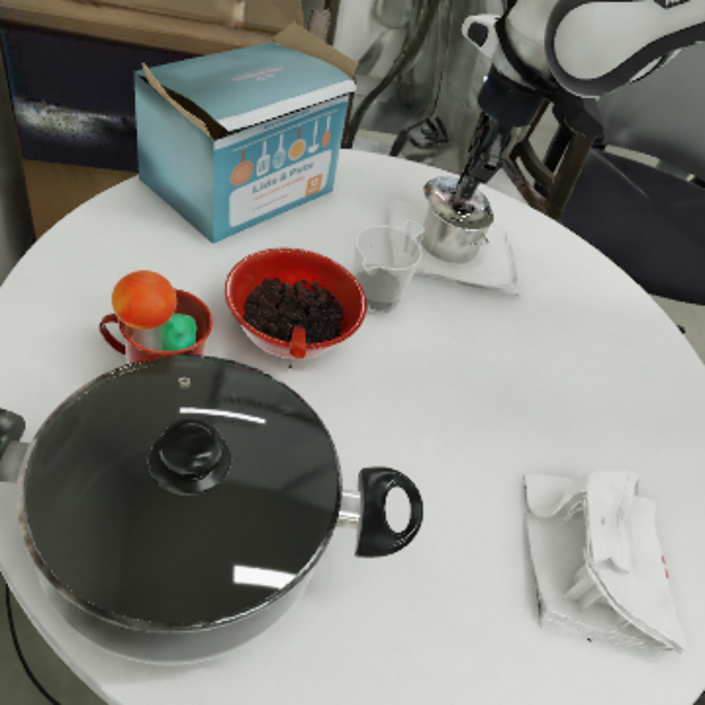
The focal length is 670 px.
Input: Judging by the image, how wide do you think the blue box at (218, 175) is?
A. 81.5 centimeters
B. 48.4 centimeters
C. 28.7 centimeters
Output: C
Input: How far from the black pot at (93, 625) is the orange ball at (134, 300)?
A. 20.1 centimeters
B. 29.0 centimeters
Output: B
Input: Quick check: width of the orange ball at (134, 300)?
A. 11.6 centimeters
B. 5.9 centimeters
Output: B
